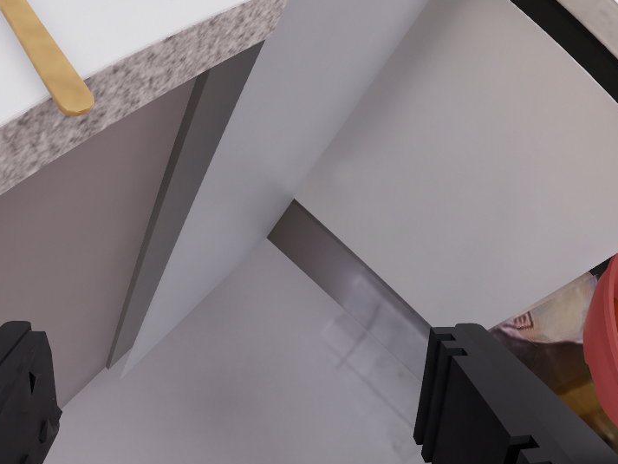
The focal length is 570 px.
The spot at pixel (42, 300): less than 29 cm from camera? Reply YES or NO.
NO
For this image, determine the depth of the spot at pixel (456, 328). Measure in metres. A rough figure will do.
It's 0.07 m away.
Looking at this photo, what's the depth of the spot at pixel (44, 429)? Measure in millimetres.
That's 58 mm.
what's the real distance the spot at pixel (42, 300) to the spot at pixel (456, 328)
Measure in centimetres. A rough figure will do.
Close to 44 cm.
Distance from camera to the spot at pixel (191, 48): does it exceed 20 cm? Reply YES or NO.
YES
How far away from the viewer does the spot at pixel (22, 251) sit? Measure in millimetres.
About 338 mm.
